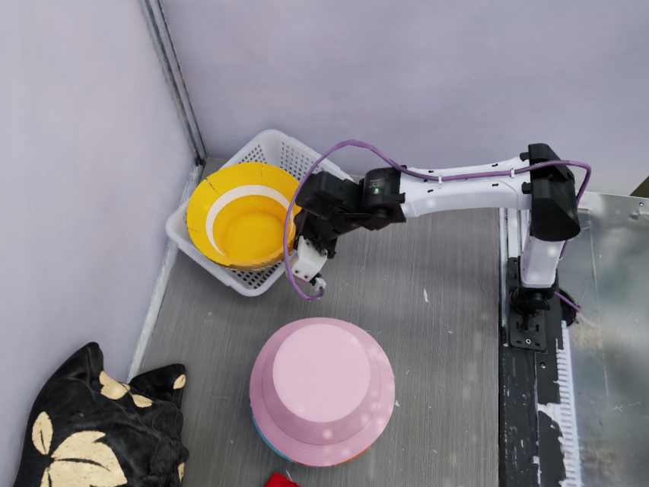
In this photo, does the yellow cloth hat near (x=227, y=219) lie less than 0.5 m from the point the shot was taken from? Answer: Nope.
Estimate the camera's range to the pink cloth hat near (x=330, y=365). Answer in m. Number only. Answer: 0.749
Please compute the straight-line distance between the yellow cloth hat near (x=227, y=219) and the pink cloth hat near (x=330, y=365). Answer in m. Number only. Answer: 0.508
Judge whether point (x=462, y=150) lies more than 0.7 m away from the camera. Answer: Yep.
